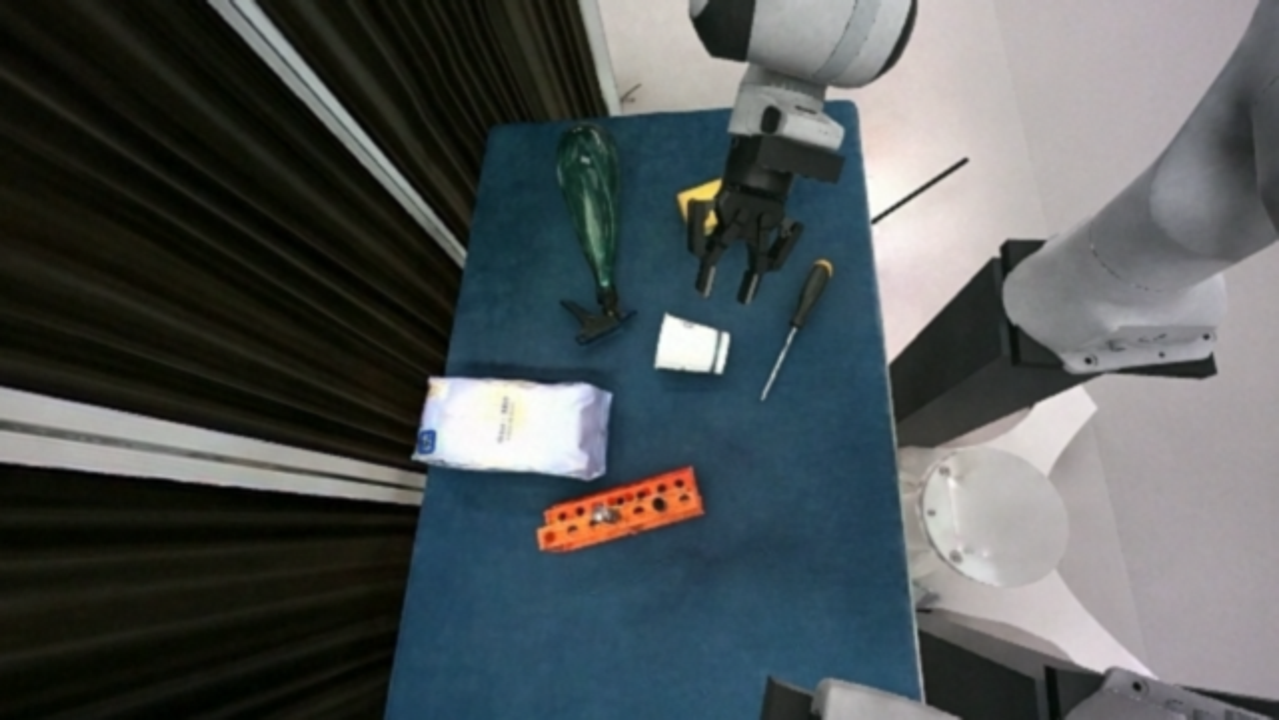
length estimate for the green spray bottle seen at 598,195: 0.203 m
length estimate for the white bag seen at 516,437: 0.250 m
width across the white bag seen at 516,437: 0.116 m
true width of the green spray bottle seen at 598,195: 0.073 m
